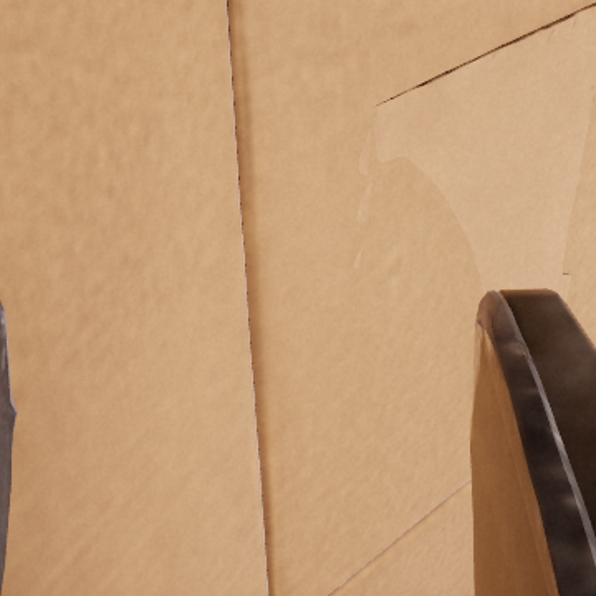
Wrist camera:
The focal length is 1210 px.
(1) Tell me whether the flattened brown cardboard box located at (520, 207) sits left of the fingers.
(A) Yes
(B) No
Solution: B
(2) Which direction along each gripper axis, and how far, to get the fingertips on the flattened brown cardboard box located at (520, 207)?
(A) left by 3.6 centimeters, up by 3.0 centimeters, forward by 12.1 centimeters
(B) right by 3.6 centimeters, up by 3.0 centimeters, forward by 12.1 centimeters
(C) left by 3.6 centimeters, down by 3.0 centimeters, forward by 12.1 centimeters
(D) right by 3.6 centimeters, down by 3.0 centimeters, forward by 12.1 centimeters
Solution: D
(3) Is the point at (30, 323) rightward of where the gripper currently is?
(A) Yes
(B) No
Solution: B
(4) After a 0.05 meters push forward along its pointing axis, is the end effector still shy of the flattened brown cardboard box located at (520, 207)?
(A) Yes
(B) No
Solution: A
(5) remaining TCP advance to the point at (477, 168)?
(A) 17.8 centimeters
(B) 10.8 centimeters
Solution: B
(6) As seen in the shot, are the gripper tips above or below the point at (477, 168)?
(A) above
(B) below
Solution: B
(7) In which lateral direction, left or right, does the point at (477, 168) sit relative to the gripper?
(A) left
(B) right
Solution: B
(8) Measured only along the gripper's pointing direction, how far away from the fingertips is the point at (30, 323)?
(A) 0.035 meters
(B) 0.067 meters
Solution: A
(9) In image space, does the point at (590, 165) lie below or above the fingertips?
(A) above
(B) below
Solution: A
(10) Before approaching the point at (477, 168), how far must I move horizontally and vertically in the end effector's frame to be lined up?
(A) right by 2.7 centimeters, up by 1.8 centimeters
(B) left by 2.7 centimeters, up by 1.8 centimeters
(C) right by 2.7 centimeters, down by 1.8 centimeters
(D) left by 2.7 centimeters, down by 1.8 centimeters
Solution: C
